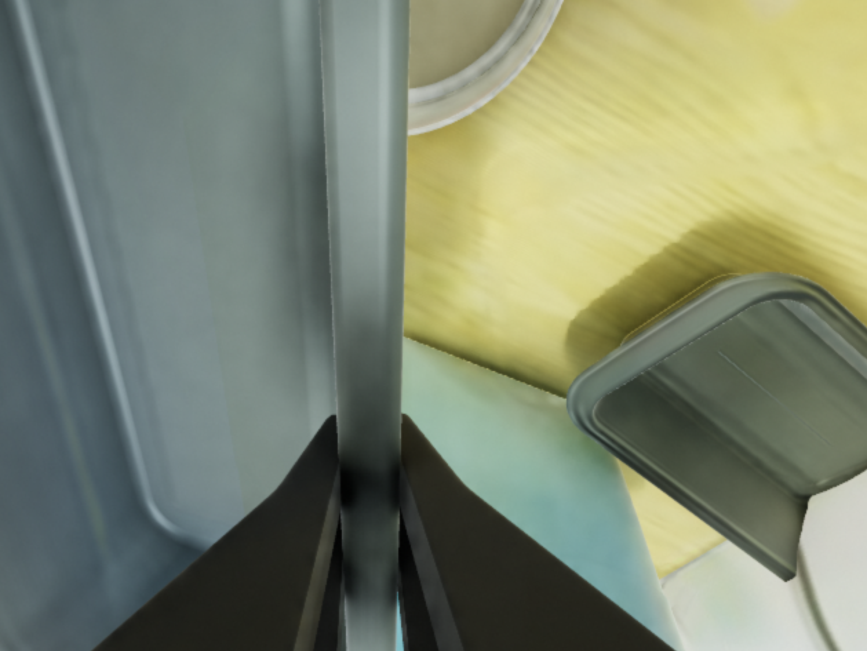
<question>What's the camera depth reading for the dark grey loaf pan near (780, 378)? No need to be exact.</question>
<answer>approx. 0.34 metres</answer>
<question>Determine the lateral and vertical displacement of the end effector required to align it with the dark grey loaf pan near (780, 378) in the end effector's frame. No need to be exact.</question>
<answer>0.24 metres right and 0.12 metres down</answer>
